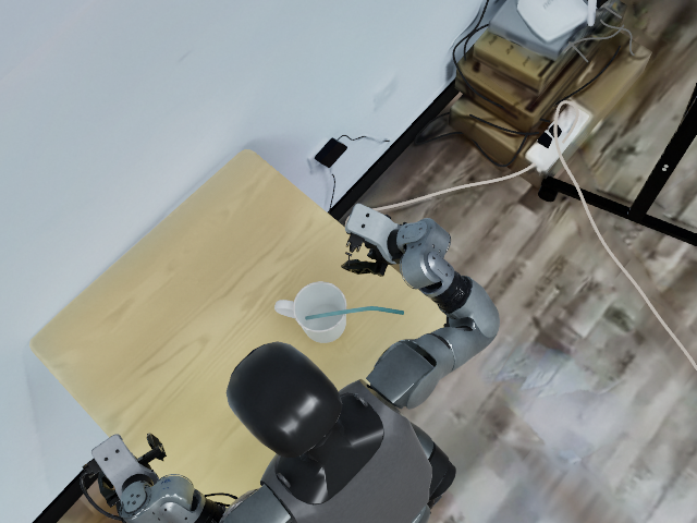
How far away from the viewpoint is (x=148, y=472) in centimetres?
125.5

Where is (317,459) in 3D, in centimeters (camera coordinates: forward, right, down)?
(101.5, -3.9, 25.1)

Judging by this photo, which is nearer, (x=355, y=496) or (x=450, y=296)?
(x=355, y=496)

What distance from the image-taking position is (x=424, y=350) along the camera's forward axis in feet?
3.80

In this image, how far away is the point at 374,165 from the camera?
7.785 feet

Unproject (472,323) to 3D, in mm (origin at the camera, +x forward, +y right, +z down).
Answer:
(1219, 189, 94)

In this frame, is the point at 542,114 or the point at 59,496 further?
the point at 542,114

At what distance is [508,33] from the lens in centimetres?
220.8

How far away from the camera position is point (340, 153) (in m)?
2.02

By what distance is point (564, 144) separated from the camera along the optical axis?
2316 mm

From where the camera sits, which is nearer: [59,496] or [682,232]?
[59,496]

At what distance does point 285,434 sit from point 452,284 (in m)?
0.40

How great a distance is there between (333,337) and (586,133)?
1.29 metres

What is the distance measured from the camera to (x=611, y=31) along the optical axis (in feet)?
7.86

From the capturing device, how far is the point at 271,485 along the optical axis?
106.1 cm

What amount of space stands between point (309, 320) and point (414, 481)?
441 millimetres

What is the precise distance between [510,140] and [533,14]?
365mm
